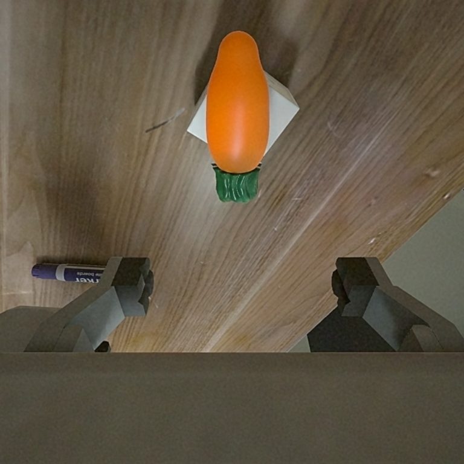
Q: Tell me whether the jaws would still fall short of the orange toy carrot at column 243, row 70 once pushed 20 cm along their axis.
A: no
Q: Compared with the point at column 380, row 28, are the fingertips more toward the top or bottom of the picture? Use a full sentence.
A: The fingertips are closer to the bottom edge than the point at column 380, row 28.
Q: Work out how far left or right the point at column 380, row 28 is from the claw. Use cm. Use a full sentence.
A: For the fingers to line up with the point at column 380, row 28, the hand should shift 9.8 cm to the right.
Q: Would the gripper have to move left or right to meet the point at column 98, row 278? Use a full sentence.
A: From the hand's current position, the point at column 98, row 278 is to the left.
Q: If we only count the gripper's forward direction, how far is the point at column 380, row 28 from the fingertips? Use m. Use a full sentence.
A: The approach-axis offset between the TCP and the point at column 380, row 28 is 0.158 m.
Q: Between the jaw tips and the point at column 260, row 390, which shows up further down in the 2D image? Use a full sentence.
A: In the 2D image, the point at column 260, row 390 appears further down.
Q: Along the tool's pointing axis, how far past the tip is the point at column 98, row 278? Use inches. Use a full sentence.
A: The fingertips would come level with the point at column 98, row 278 after a forward move of 5.5 in.
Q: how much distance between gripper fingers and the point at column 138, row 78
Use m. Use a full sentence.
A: The point at column 138, row 78 is located 0.180 m from the end effector's fingertips.
